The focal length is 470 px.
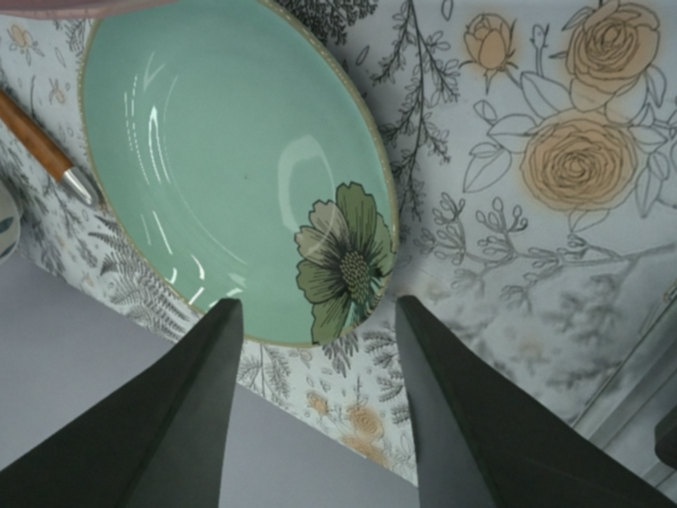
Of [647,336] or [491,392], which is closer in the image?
[491,392]

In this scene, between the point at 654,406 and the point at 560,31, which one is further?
the point at 654,406

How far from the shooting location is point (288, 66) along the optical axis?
206 mm

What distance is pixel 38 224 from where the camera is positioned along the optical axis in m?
0.419

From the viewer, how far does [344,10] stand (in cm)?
19.3

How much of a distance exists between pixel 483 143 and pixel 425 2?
5.8 cm

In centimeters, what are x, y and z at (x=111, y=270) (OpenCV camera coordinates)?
(-19.5, 1.4, 39.6)

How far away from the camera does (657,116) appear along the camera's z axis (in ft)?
0.531

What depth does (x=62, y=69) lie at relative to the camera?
29.5 cm

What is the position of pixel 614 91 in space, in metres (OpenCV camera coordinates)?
(0.095, -0.056, 0.164)

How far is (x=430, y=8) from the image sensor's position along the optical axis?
0.583ft

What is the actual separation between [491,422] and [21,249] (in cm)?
52.4

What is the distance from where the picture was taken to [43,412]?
0.402 m

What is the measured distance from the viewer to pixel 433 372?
0.271ft

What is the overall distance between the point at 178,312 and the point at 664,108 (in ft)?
1.109

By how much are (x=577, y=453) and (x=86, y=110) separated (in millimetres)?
280
